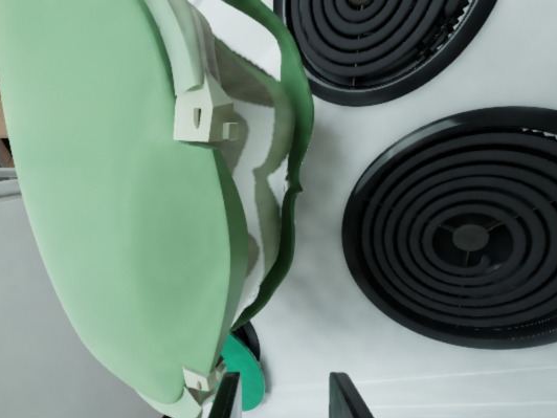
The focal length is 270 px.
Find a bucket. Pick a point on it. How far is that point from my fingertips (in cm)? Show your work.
Where the fingertips would meet: pixel (283, 398), depth ≈ 9.9 cm
Bucket: pixel (96, 85), depth ≈ 10.2 cm
Ahead = object depth − fingertip depth = 10.2 − 9.9 = 0.3 cm
Right of the fingertips ≈ -7.1 cm
Down from the fingertips ≈ -11.8 cm
Total distance = √(ahead² + right² + down²) = √(0.3² + (-7.1)² + (-11.8)²) = 13.8 cm
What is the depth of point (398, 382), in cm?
34.6
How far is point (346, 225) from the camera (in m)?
0.312
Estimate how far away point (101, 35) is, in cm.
9.4
